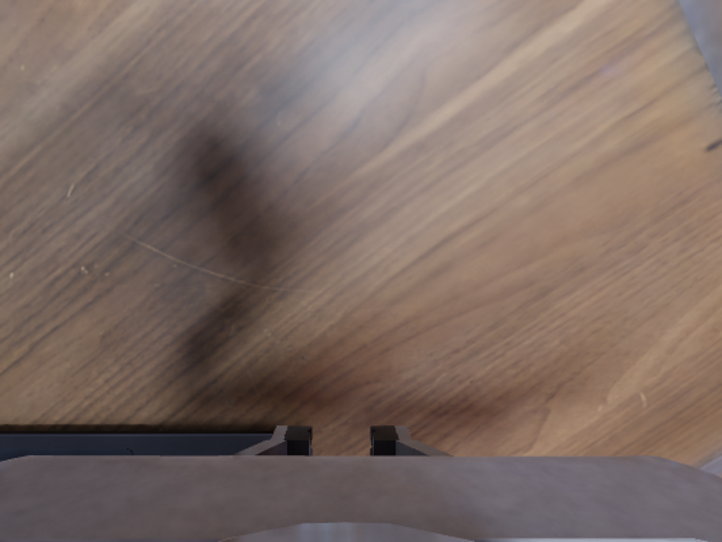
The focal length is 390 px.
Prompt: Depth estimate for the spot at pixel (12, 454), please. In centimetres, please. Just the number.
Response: 18.6

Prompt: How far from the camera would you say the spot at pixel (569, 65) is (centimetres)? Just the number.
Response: 17.1

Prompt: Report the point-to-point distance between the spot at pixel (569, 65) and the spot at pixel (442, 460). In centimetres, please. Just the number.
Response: 16.6

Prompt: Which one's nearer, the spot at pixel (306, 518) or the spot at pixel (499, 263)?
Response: spot at pixel (306, 518)

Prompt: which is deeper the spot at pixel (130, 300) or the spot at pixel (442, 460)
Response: spot at pixel (130, 300)

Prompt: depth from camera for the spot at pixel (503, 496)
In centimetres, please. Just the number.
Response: 9.3

